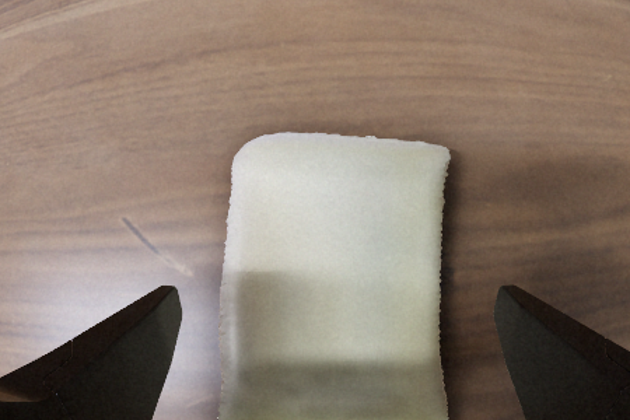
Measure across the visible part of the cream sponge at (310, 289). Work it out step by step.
True size ~ 7.1 cm
Endpoints: (219, 288), (439, 292)
Size in the image = sqrt((439 - 219)**2 + (292 - 288)**2) = 220 px
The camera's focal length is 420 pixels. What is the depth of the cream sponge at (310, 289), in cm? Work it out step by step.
Depth = focal length * true size / size in the image = 420 * 7.1 / 220 = 13.6 cm
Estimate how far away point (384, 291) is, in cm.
13.1
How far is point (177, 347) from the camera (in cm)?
14.3
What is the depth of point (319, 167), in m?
0.136
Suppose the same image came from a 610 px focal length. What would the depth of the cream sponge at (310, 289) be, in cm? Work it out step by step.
Depth = focal length * true size / size in the image = 610 * 7.1 / 220 = 19.7 cm
